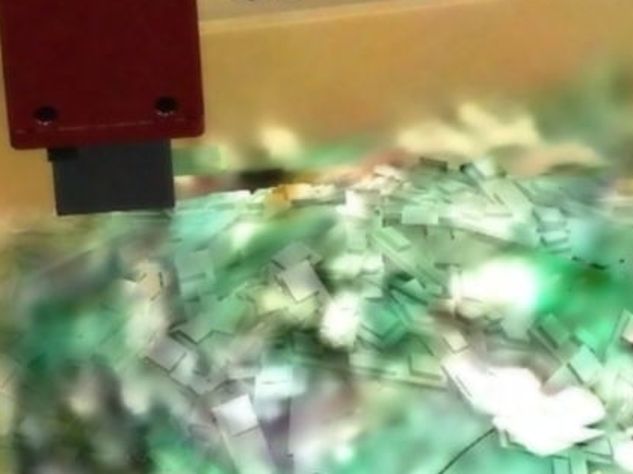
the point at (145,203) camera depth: 1.45 meters
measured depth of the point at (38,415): 1.47 meters
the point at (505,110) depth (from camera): 1.56 meters
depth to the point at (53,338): 1.49 meters
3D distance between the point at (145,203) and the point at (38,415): 0.06 meters
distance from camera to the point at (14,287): 1.52 meters
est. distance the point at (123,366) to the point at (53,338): 0.03 meters
